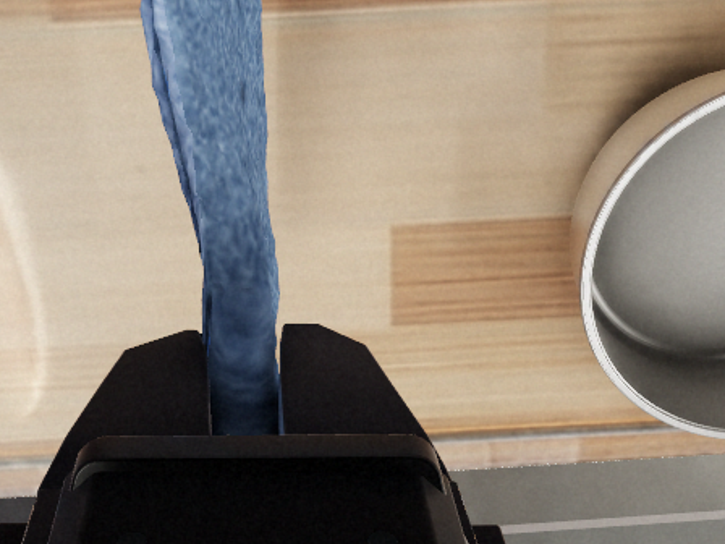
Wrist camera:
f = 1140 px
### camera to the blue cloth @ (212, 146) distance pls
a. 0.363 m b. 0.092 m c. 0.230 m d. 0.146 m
d.

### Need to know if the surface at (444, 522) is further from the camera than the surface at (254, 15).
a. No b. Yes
a.

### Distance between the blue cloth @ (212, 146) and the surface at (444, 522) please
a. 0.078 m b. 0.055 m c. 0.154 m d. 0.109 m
a.

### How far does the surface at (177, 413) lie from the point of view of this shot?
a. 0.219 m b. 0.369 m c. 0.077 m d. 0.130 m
d.

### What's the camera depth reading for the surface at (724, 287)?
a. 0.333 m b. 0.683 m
a.

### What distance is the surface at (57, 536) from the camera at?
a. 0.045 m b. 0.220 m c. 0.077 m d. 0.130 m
c.

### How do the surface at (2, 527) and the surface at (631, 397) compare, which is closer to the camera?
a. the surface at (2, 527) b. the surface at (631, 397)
a.

